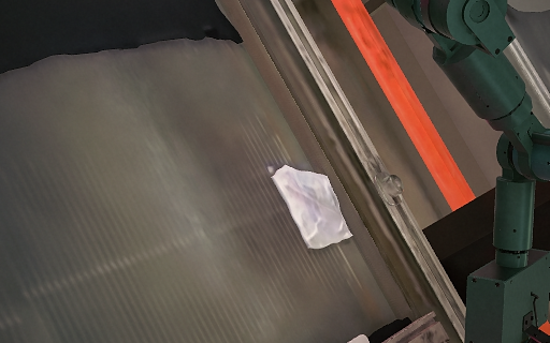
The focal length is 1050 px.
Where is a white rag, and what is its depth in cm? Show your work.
Position in the image: (328, 222)
Edge pixels: (295, 169), (333, 243)
Span in the image = √((333 - 295)² + (243 - 169)²) = 83 px
True span ≈ 11.0 cm
Distance = focal length · true span / span in the image = 1050 · 11.0 / 83 = 139.2 cm
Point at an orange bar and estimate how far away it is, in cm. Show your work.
Position in the image: (463, 192)
Edge pixels: (392, 106), (414, 93)
Span in the image = √((414 - 392)² + (106 - 93)²) = 26 px
True span ≈ 5.9 cm
Distance = focal length · true span / span in the image = 1050 · 5.9 / 26 = 238.3 cm
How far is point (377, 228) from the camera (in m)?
1.462
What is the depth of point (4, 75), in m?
1.103
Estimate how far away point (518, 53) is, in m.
2.087
